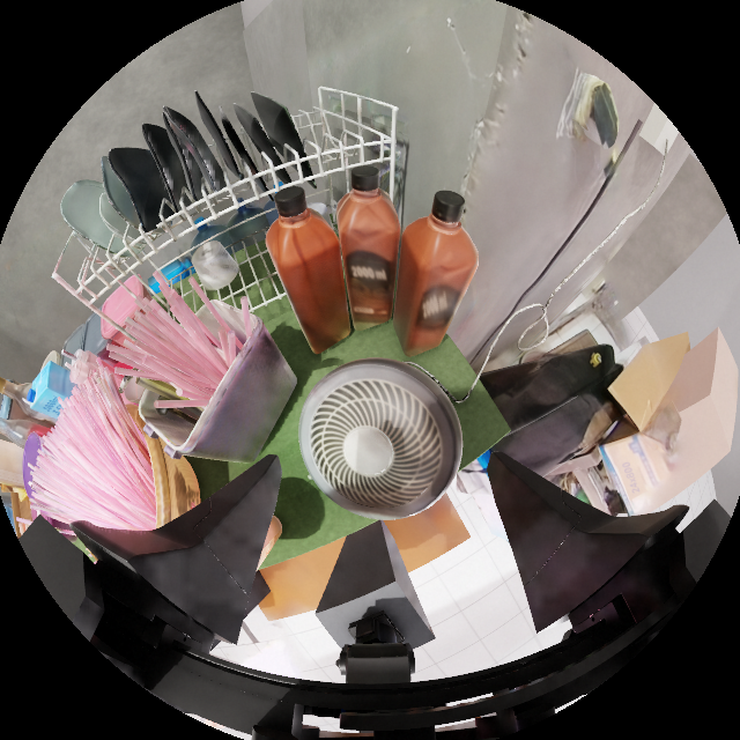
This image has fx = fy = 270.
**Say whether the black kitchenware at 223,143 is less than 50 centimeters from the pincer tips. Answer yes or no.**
Yes

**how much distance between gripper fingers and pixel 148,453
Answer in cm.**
Roughly 34.5 centimeters

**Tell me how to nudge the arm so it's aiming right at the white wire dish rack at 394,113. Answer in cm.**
Right: 2.1 centimeters, then up: 26.7 centimeters

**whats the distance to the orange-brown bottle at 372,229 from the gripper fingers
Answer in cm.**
Roughly 25.4 centimeters

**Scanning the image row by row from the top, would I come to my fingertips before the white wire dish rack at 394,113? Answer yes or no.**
No

